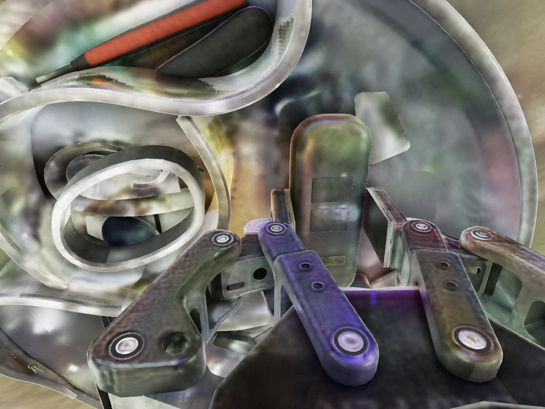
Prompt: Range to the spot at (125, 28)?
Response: 14.4 centimetres

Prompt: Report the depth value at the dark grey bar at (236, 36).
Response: 14.0 centimetres

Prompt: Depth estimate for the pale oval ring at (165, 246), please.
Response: 18.1 centimetres

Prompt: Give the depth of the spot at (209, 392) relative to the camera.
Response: 7.8 centimetres

